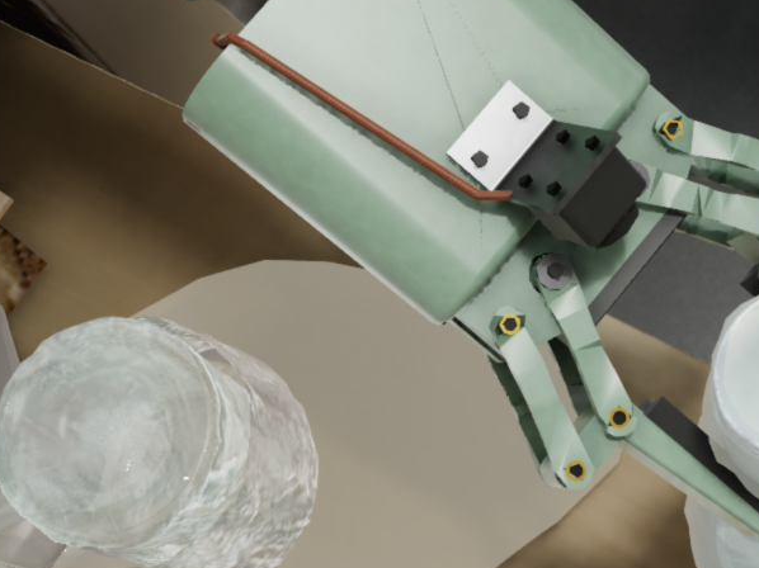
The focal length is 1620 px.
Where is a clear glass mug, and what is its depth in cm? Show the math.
Position in the image: (133, 434)
Opposite edges: (86, 555), (157, 325)
Size in pixels = sqrt((157 - 86)^2 + (555 - 325)^2) = 241 px
Actual size: about 8.9 cm
Distance from the camera = focal length * actual size / size in pixels = 1620 * 8.9 / 241 = 59.8 cm
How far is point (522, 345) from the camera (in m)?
0.45
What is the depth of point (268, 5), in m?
0.44
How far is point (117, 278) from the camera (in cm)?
72.9
